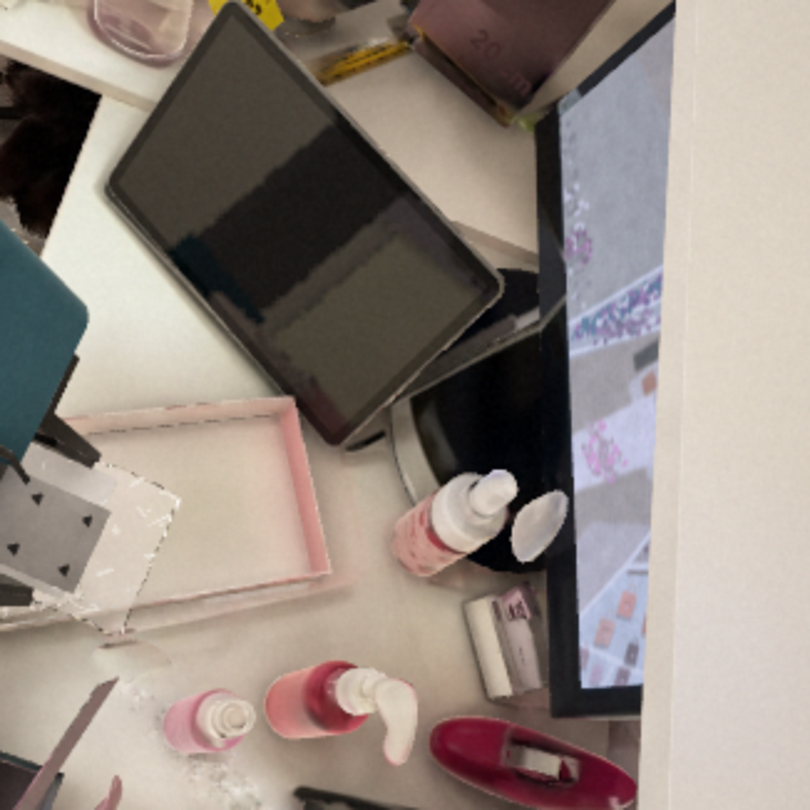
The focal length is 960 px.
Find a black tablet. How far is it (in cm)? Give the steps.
Position in the image: (279, 142)
Edge pixels: (164, 94), (423, 370)
Apparent span = √((423 - 164)² + (370 - 94)²) = 378 px
Real span ≈ 25.7 cm
Distance = focal length · real span / apparent span = 960 · 25.7 / 378 = 65.3 cm
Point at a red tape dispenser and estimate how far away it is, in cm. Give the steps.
Position in the image: (493, 766)
Edge pixels: (430, 735), (631, 802)
Apparent span = √((631 - 430)² + (802 - 735)²) = 212 px
Real span ≈ 13.2 cm
Distance = focal length · real span / apparent span = 960 · 13.2 / 212 = 59.8 cm
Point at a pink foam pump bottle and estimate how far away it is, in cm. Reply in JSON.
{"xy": [428, 557], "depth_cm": 62.4}
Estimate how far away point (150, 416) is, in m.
0.635
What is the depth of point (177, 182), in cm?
67.2
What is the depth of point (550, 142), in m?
0.723
